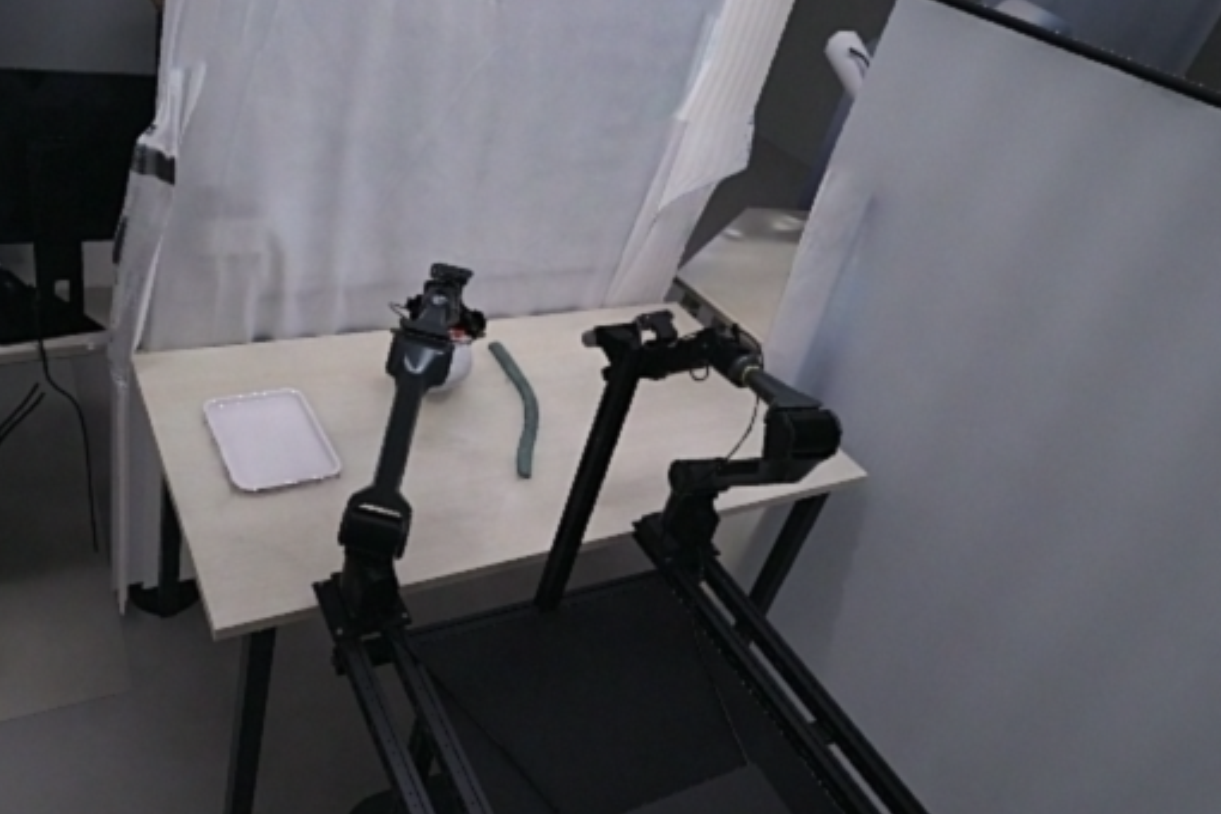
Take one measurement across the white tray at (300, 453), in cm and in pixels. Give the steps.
True size ≈ 20.0 cm
Edges: (217, 447), (322, 428)
Size in pixels = √((322 − 217)² + (447 − 428)²) = 107 px
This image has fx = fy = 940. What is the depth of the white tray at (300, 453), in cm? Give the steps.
Depth = focal length × true size / size in pixels = 940 × 20.0 / 107 = 175.7 cm
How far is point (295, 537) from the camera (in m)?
1.571
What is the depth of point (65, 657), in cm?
212.4
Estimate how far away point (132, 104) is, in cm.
176.9
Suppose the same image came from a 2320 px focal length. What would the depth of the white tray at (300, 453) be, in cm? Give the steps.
Depth = focal length × true size / size in pixels = 2320 × 20.0 / 107 = 433.6 cm
